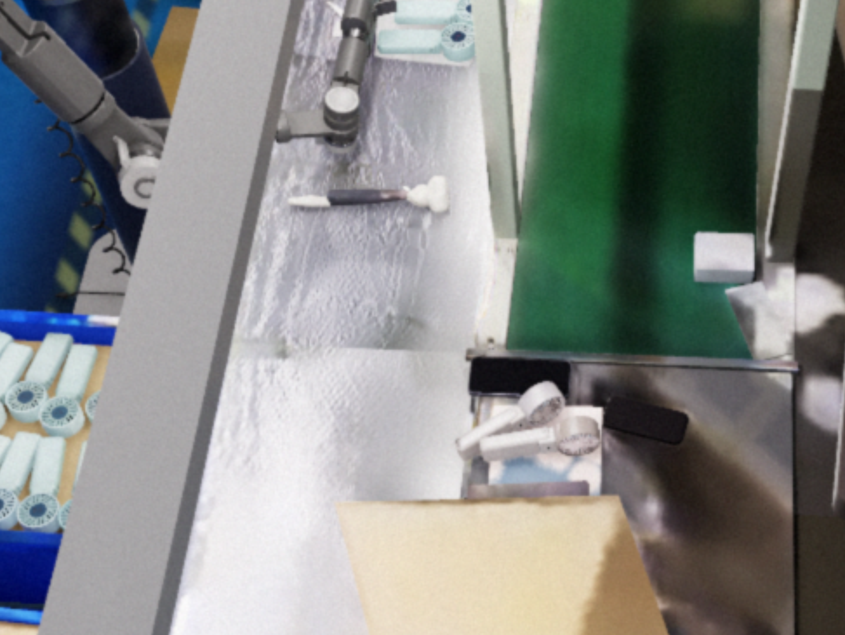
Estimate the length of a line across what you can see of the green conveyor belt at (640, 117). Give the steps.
Real span ≈ 39.2 cm
Edges: (532, 113), (757, 122)
Span in pixels = √((757 − 532)² + (122 − 113)²) = 225 px
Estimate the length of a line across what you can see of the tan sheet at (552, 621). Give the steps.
Real span ≈ 40.4 cm
Edges: (367, 626), (664, 619)
Span in pixels = √((664 − 367)² + (626 − 619)²) = 297 px
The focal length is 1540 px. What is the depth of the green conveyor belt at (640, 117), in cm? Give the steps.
Distance = focal length × real span ÷ span in pixels = 1540 × 39.2 ÷ 225 = 268.3 cm
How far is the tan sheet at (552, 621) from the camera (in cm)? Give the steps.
Distance = focal length × real span ÷ span in pixels = 1540 × 40.4 ÷ 297 = 209.5 cm
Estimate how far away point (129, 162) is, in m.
2.280
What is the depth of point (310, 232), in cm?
254.9
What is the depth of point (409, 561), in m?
2.150
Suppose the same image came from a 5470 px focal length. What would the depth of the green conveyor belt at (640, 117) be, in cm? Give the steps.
Distance = focal length × real span ÷ span in pixels = 5470 × 39.2 ÷ 225 = 953.0 cm
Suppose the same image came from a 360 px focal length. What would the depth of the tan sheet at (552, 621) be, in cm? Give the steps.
Distance = focal length × real span ÷ span in pixels = 360 × 40.4 ÷ 297 = 49.0 cm
